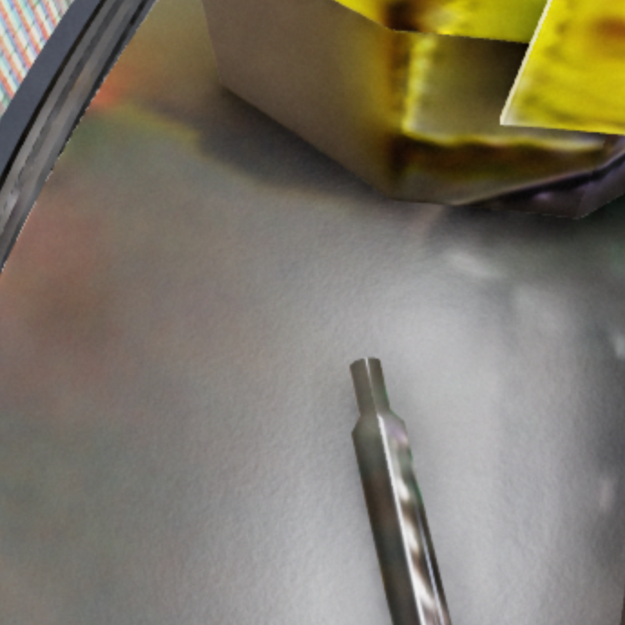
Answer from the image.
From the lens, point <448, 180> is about 142 mm away.
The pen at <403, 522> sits 110 mm from the camera.
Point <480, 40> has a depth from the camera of 108 mm.
